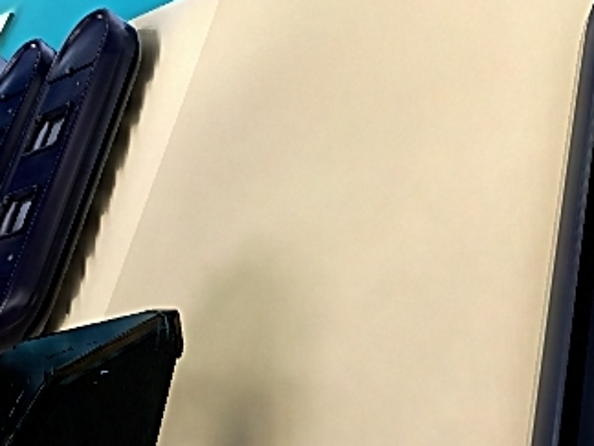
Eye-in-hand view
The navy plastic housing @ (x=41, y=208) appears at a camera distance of thirty-five centimetres.
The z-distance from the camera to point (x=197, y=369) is twenty-seven centimetres.
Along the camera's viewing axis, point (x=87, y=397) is eight centimetres out.
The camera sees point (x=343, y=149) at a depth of twenty-six centimetres.
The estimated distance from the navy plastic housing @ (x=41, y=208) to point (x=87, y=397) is twenty-eight centimetres.
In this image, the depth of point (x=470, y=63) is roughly twenty-four centimetres.
